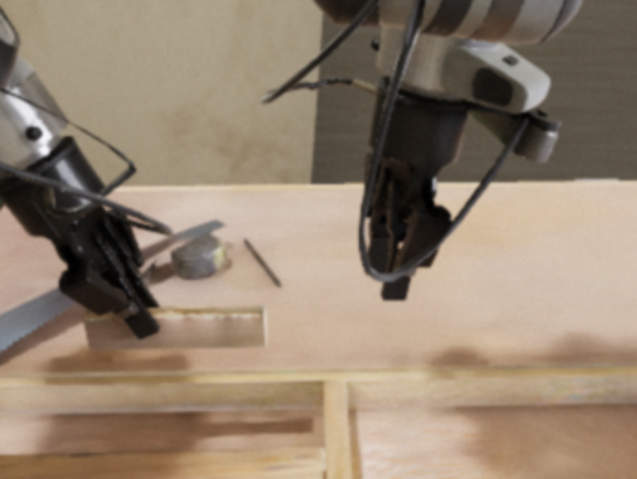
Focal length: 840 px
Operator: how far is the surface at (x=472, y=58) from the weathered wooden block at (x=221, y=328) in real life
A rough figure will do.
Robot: 33 centimetres.
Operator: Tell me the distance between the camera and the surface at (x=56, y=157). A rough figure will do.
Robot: 67 centimetres.
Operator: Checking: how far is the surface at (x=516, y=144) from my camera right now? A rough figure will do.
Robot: 65 centimetres.
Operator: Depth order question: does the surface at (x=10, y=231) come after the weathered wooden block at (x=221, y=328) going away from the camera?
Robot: Yes.
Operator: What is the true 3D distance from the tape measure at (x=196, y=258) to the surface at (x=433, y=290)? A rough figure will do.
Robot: 29 centimetres.
